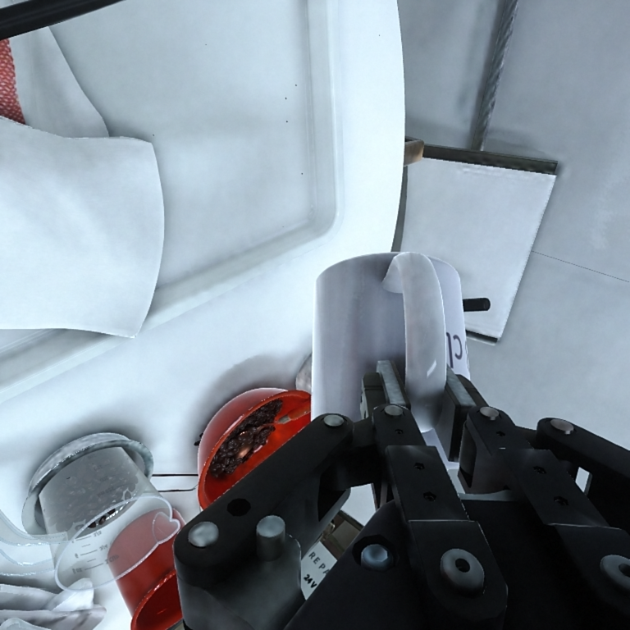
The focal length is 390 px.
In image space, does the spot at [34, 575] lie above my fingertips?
No.
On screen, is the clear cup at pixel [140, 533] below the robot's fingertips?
Yes.
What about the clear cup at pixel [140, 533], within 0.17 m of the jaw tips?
No.
